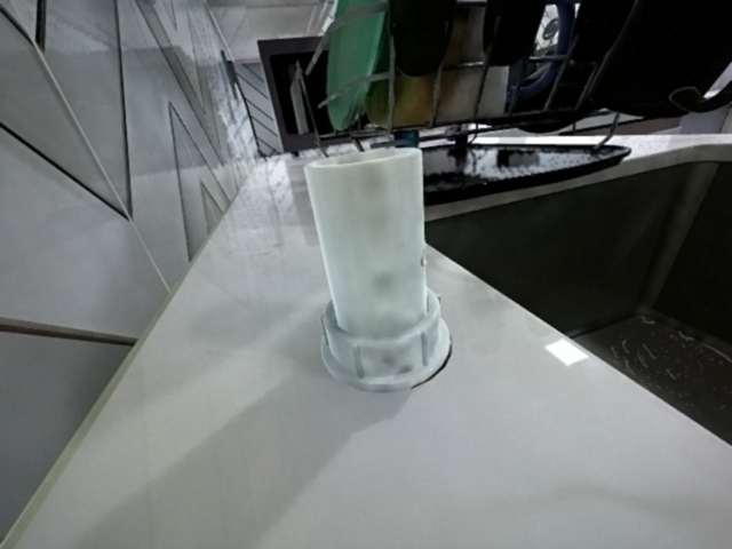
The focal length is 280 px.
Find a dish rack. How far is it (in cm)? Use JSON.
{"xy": [601, 21], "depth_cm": 17.0}
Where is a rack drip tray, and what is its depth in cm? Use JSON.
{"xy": [448, 175], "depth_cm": 30.4}
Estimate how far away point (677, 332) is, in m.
0.378
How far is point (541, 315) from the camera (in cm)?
36.2
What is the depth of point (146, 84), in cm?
19.3
